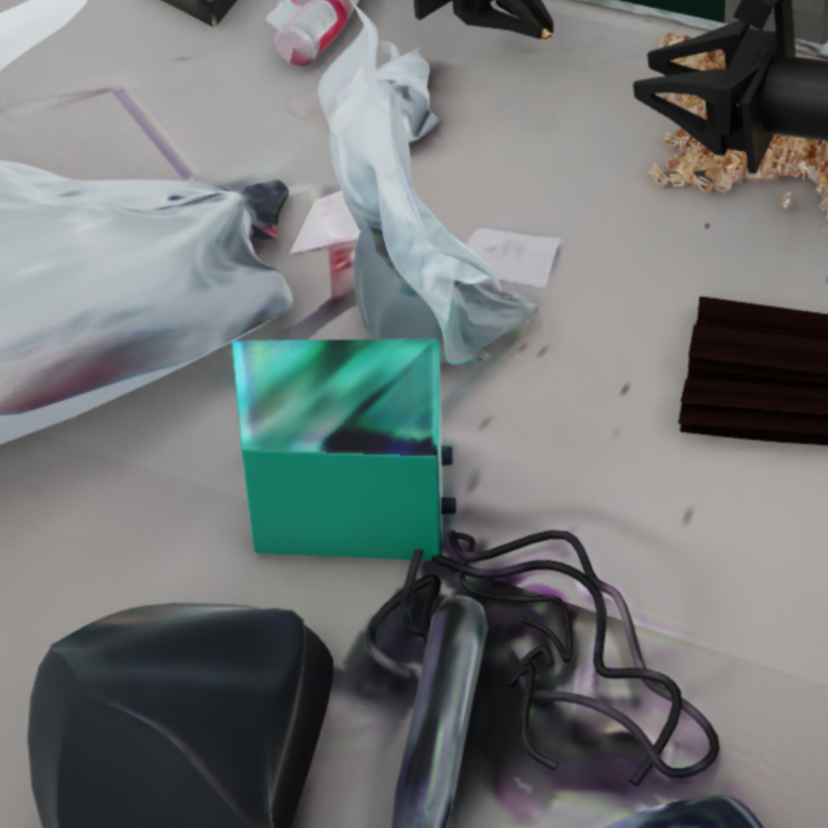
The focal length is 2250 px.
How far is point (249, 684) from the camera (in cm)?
128.2
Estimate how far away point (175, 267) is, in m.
1.580
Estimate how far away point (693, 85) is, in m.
1.596
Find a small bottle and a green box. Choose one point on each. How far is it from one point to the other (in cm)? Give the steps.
Small bottle: pixel (323, 12), depth ≈ 185.5 cm
Green box: pixel (306, 457), depth ≈ 141.1 cm
Difference in the image plane ≈ 31.4 cm
Depth difference = 185.5 − 141.1 = 44.4 cm
Distance = √(difference in the image plane² + depth difference²) = √(31.4² + 44.4²) = 54.4 cm
